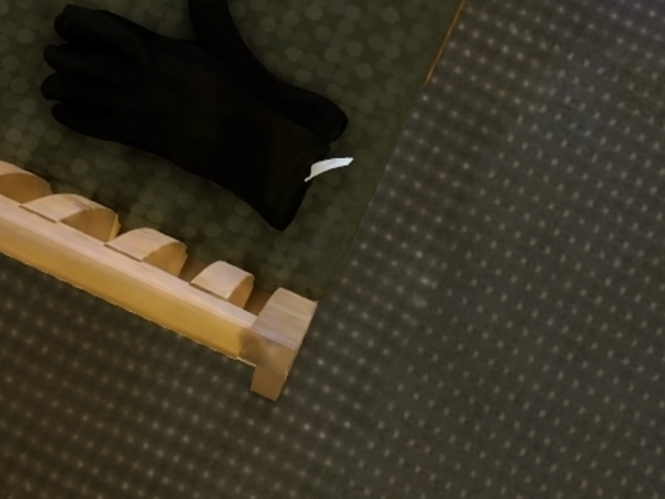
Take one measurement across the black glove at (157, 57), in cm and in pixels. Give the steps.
Physical size ~ 24.5 cm
Opposite edges: (63, 12), (331, 142)
Size in pixels = sqrt((331 - 63)**2 + (142 - 12)**2) = 298 px
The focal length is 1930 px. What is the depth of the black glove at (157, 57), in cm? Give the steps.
Distance from the camera = focal length * physical size / size in pixels = 1930 * 24.5 / 298 = 158.7 cm
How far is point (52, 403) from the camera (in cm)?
228.0
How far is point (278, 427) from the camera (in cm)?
229.3
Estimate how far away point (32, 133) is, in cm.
162.3
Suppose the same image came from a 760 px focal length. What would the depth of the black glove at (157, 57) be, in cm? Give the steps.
Distance from the camera = focal length * physical size / size in pixels = 760 * 24.5 / 298 = 62.5 cm
